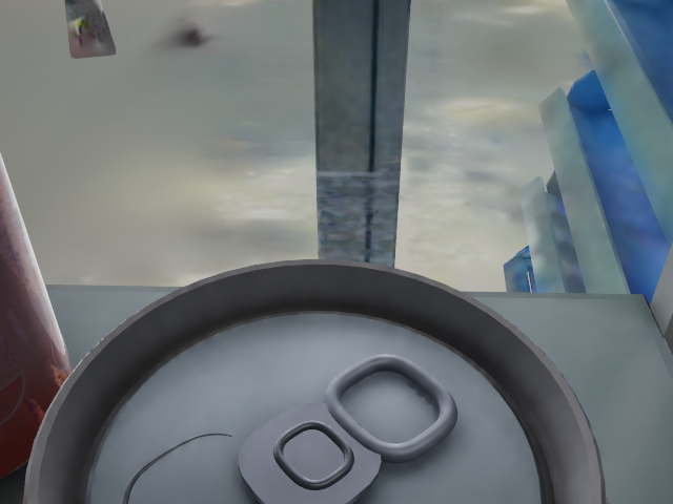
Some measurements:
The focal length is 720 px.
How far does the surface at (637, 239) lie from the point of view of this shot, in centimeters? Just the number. 55.5
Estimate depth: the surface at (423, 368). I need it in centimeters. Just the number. 8.3
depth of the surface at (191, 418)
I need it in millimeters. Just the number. 76
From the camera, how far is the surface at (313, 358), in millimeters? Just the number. 84
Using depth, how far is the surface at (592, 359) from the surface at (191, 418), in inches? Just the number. 7.7
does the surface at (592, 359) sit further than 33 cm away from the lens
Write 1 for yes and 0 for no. 0
